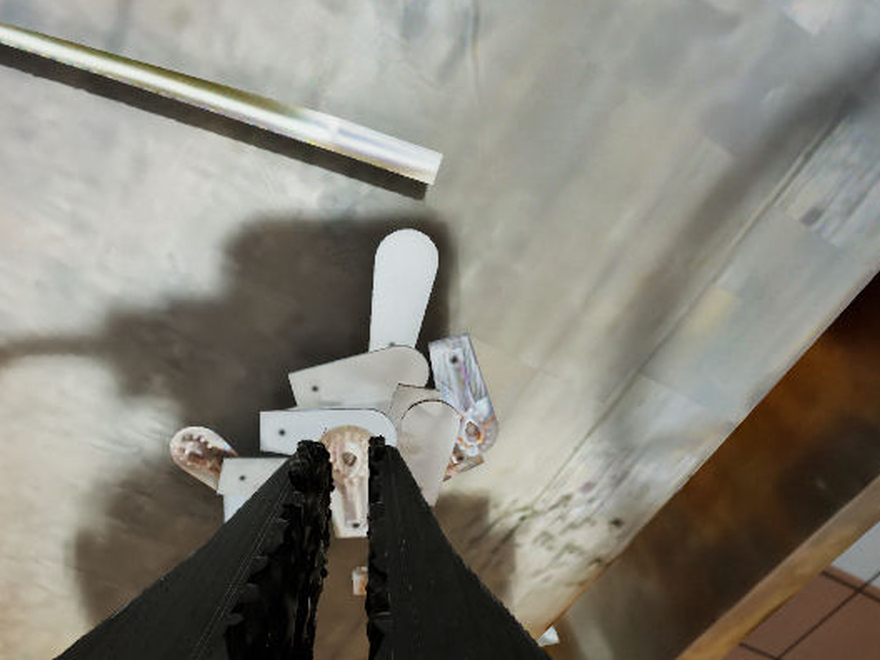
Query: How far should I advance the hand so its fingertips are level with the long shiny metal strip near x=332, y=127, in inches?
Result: 0.6 inches
